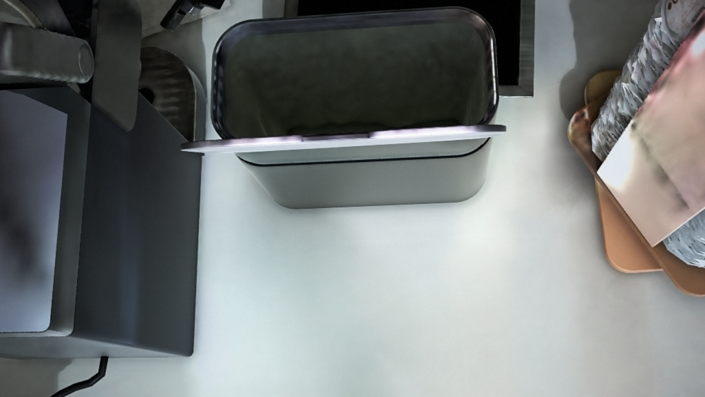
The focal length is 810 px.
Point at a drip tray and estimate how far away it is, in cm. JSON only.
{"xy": [200, 129], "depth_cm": 90.0}
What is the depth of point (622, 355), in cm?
81.1
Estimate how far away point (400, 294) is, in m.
0.85
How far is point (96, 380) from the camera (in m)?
0.82
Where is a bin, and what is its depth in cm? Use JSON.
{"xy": [314, 136], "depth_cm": 55.5}
